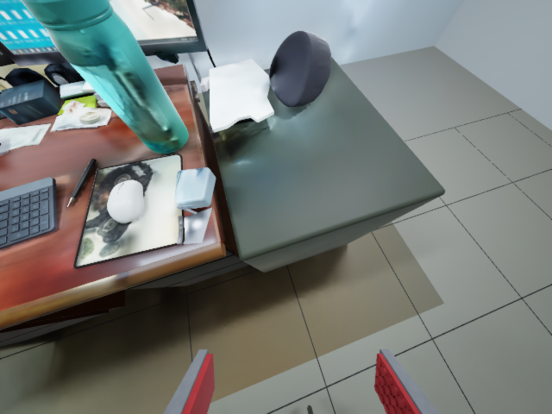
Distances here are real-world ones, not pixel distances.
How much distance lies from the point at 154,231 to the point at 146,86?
0.920 ft

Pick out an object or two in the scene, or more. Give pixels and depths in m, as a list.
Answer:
- white computer mouse [130, 194]: 0.349 m
- white papers [250, 99]: 0.515 m
- white card [199, 222]: 0.354 m
- teal water bottle [159, 127]: 0.367 m
- dark rounded disc [297, 65]: 0.521 m

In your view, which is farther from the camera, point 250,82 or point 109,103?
point 250,82

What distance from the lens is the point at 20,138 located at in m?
0.456

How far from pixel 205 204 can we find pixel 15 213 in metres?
0.403

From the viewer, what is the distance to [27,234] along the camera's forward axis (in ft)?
1.107

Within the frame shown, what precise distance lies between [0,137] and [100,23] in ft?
1.837

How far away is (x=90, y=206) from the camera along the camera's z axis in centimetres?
37.0

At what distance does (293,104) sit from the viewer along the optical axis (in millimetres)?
509

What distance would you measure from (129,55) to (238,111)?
0.837 ft

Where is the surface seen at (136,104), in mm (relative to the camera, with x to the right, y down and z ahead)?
(-269, -197, 318)

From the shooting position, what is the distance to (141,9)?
15.90 inches

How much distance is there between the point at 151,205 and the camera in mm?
369

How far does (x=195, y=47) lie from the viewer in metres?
0.474

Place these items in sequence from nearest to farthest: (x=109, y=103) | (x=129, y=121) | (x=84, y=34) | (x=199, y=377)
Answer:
1. (x=199, y=377)
2. (x=84, y=34)
3. (x=109, y=103)
4. (x=129, y=121)

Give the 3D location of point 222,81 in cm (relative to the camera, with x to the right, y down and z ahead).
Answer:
(-17.7, -41.9, 55.0)

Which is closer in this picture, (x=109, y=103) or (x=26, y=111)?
(x=109, y=103)

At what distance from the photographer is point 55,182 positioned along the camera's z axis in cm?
38.3
